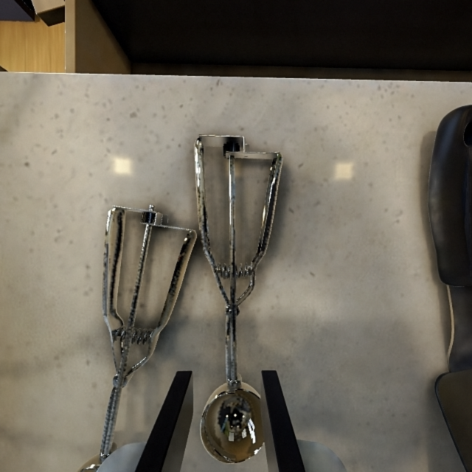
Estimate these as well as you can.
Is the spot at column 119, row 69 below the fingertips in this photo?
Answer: No.
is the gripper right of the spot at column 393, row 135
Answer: No.
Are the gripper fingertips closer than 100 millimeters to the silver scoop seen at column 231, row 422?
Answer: Yes.
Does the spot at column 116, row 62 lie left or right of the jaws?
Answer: left
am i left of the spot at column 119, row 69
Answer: No.
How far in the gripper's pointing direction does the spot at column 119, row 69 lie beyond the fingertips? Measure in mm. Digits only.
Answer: 216
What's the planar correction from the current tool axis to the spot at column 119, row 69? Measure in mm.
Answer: 178 to the left / 323 up
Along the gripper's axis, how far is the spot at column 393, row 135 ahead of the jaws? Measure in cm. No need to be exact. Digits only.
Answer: 6
